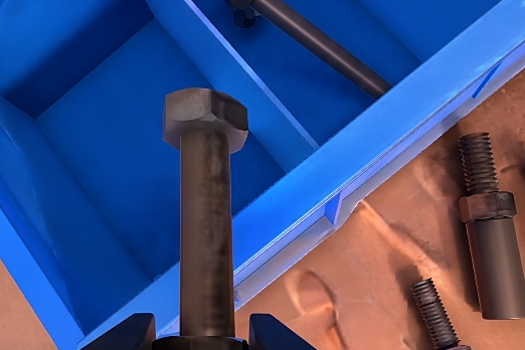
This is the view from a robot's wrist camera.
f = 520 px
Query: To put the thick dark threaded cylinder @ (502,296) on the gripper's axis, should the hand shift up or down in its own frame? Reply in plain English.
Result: For pointing at the thick dark threaded cylinder @ (502,296), the required vertical shift in the end effector's frame is down.
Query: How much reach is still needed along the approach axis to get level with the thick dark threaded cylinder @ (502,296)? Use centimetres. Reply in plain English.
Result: The along-axis distance from the fingertips to the thick dark threaded cylinder @ (502,296) works out to 14.1cm.
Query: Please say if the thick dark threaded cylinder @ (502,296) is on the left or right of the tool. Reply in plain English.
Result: With respect to the fingers, the thick dark threaded cylinder @ (502,296) is located on the right.
